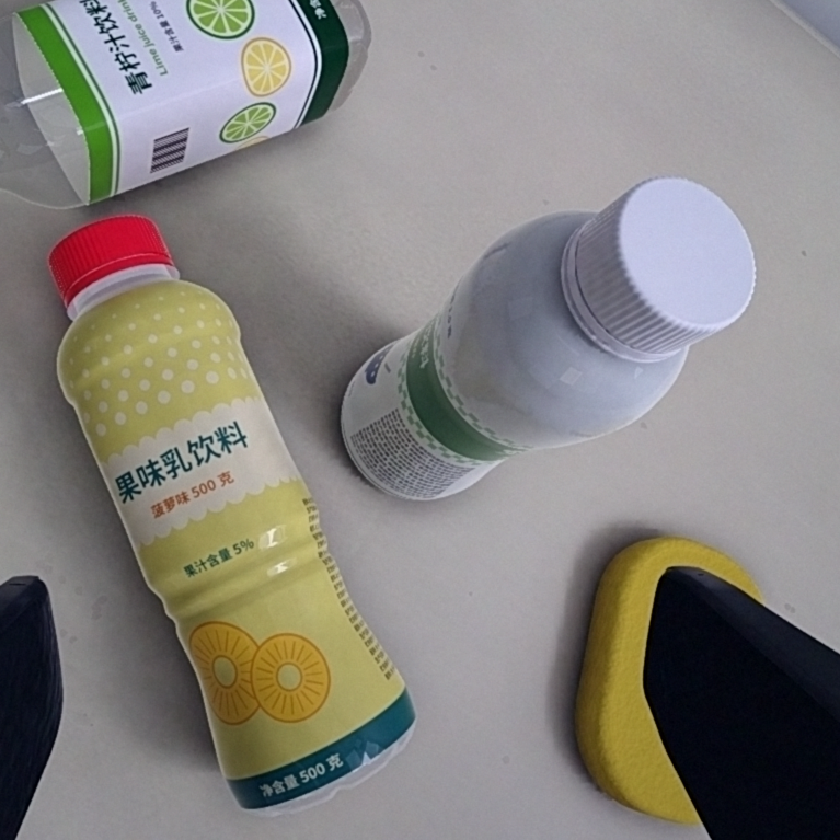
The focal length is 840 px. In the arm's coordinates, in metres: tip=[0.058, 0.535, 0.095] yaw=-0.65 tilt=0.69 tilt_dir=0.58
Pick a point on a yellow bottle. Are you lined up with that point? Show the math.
Yellow bottle: at (276, 612)
Where the gripper would land if lowered straight down: (204, 634)
Offset right in the picture ≈ 0.020 m
Offset up in the picture ≈ 0.007 m
Picture right, in the arm's axes = (cos(yaw), sin(yaw)) = (cos(-0.65), sin(-0.65)) = (0.796, -0.605)
Picture up, in the arm's axes = (-sin(yaw), cos(yaw)) = (0.605, 0.796)
Move = offset right × picture right + offset up × picture up = 0.020 × (0.796, -0.605) + 0.007 × (0.605, 0.796) = (0.020, -0.007) m
Target = tip + move = (0.058, 0.535) + (0.020, -0.007) = (0.078, 0.528) m
Length of the move = √(0.020² + (-0.007)²) = 0.021 m
Lined up (within 0.02 m)? 0.021 ≥ 0.02, so no
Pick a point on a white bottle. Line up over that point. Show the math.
White bottle: at (422, 398)
Where the gripper would land if lowered straight down: (204, 634)
Offset right in the picture ≈ 0.064 m
Offset up in the picture ≈ 0.073 m
Picture right, in the arm's axes = (cos(yaw), sin(yaw)) = (cos(-0.65), sin(-0.65)) = (0.796, -0.605)
Picture up, in the arm's axes = (-sin(yaw), cos(yaw)) = (0.605, 0.796)
Move = offset right × picture right + offset up × picture up = 0.064 × (0.796, -0.605) + 0.073 × (0.605, 0.796) = (0.095, 0.019) m
Target = tip + move = (0.058, 0.535) + (0.095, 0.019) = (0.153, 0.554) m
Length of the move = √(0.095² + 0.019²) = 0.097 m
Already lined up (within 0.02 m)? 0.097 ≥ 0.02, so no
